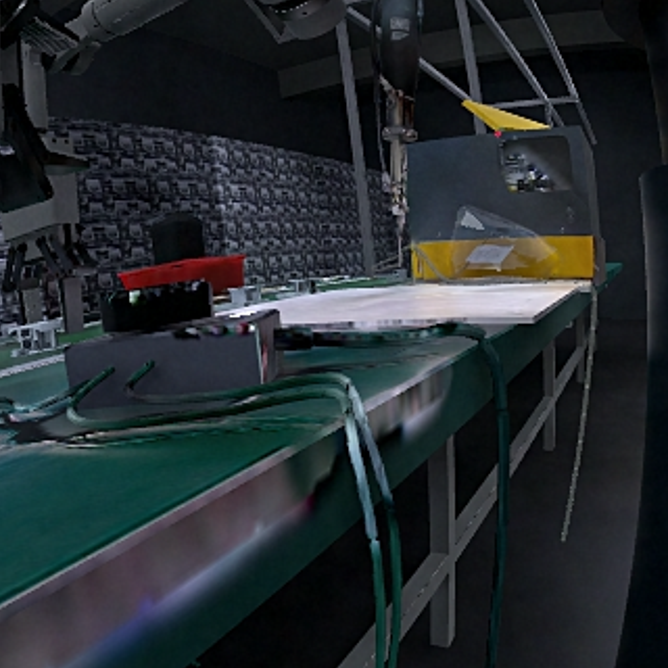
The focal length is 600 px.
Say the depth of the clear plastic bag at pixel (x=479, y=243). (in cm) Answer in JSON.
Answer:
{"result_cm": 101.3}
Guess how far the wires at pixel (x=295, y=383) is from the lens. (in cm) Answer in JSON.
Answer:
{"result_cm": 18.5}
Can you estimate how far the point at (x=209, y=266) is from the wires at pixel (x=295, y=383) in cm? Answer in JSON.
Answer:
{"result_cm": 127.2}
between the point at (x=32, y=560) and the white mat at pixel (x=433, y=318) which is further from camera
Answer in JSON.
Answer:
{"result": "white mat at pixel (x=433, y=318)"}
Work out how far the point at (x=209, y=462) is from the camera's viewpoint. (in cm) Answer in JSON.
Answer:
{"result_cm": 14.7}
